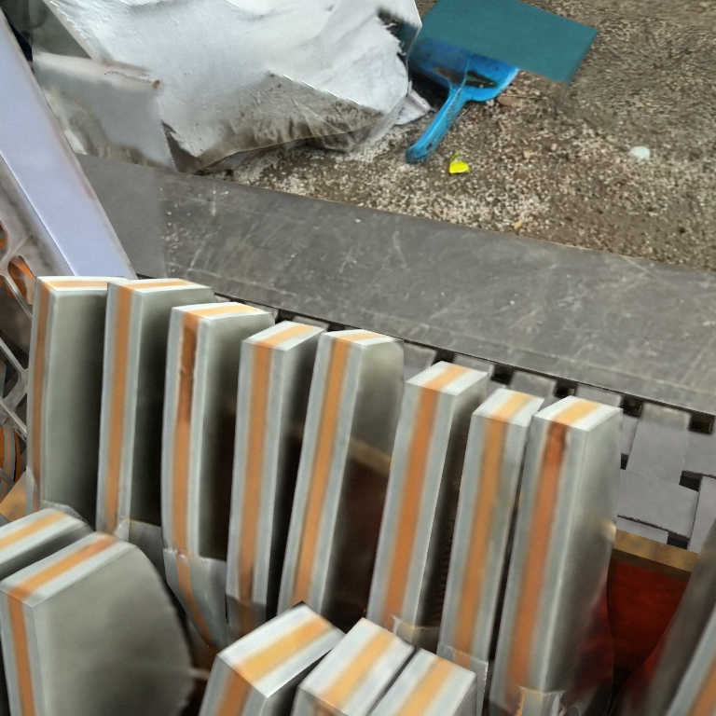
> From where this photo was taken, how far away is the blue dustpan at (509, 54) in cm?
around 119.7 centimeters
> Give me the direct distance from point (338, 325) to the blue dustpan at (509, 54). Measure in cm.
around 90.7 centimeters
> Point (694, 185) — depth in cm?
around 100.7 centimeters
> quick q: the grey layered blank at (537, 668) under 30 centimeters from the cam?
yes
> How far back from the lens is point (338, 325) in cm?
around 45.0 centimeters
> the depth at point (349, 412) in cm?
around 18.2 centimeters
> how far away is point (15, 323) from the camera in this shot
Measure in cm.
around 39.4 centimeters
